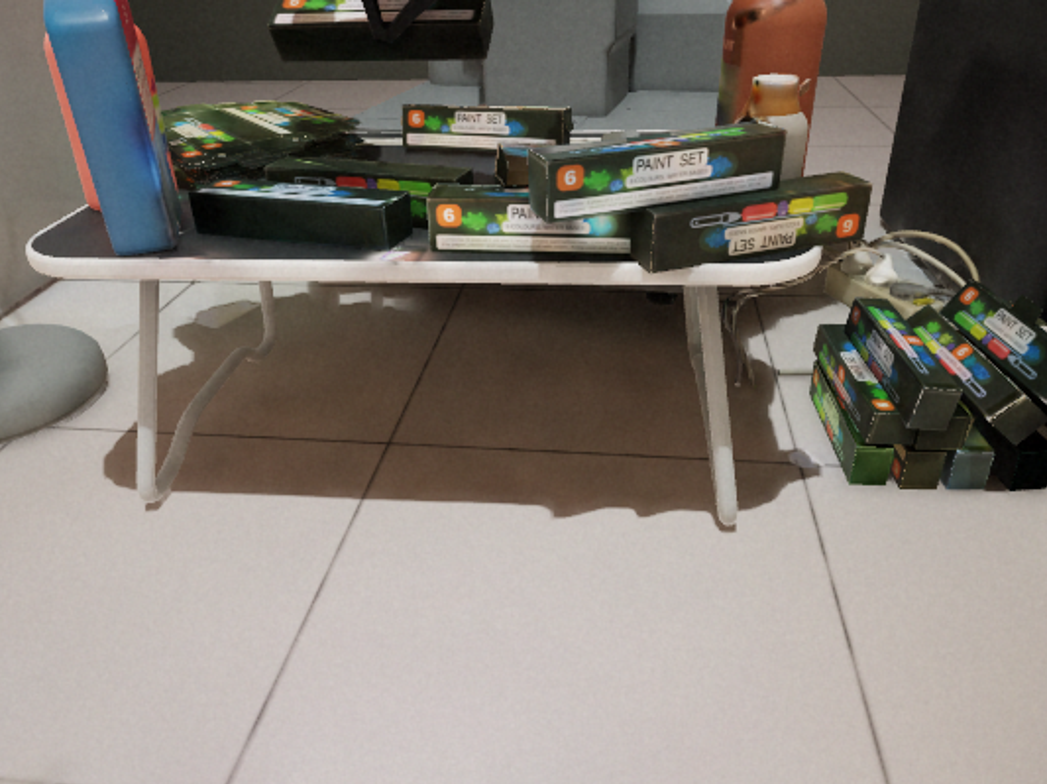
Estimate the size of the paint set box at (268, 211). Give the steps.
Actual size ≈ 18.0 cm
Endpoints: (190, 206), (412, 222)
Size in pixels = sqrt((412 - 190)^2 + (222 - 206)^2) = 223 px
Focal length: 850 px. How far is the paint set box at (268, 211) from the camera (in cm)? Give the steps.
Distance from the camera = focal length * actual size / size in pixels = 850 * 18.0 / 223 = 68.6 cm
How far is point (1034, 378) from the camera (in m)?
0.735
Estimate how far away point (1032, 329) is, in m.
0.755
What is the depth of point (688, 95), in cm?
117.4
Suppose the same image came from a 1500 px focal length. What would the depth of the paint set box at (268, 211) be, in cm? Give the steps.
Distance from the camera = focal length * actual size / size in pixels = 1500 * 18.0 / 223 = 121.1 cm
